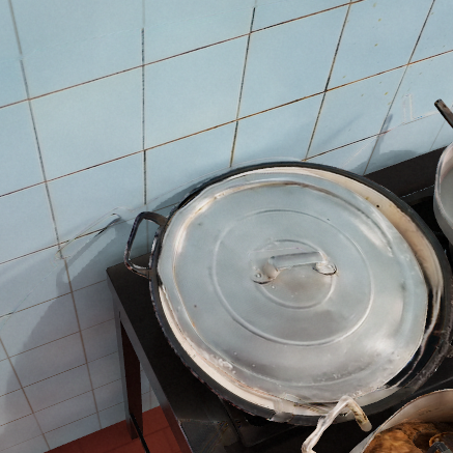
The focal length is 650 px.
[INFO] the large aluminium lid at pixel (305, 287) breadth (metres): 0.390
